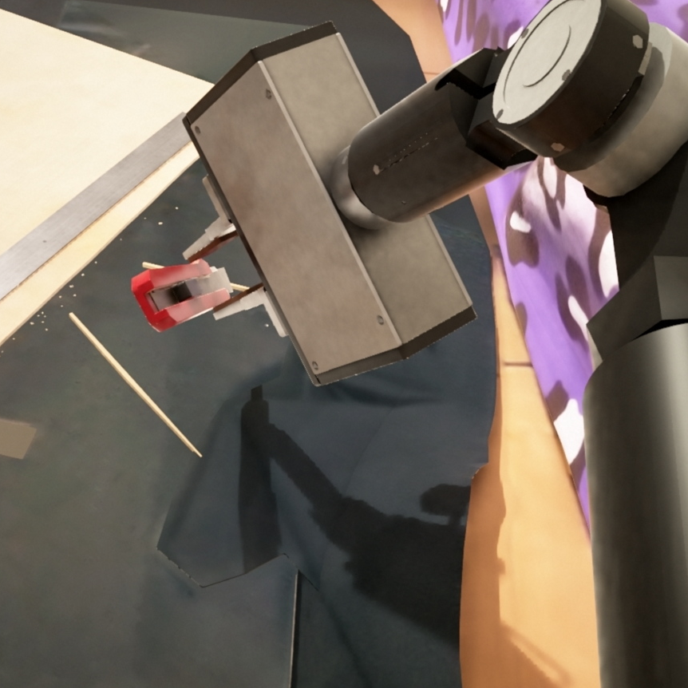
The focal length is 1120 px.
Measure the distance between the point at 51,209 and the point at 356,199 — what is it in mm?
390

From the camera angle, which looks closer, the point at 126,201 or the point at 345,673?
the point at 345,673

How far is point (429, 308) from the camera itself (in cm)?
47.3

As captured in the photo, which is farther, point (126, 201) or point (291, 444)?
point (126, 201)

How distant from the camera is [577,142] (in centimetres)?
34.7

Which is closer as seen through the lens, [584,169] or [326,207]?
[584,169]

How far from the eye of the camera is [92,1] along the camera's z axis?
41.84 inches

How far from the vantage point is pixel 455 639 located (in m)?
0.51

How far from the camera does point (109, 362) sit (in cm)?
67.5

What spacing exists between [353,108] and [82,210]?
1.178 ft

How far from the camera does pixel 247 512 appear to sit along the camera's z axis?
0.59m

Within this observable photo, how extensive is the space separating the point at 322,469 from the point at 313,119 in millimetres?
229

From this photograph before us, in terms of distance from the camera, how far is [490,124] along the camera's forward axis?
0.37m

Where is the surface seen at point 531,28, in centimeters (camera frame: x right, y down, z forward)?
(6.3, -10.5, 37.3)

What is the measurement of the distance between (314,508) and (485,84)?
28.7 cm

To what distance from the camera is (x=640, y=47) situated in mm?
337

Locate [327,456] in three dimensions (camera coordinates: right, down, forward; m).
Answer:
(-0.009, 0.063, 0.632)
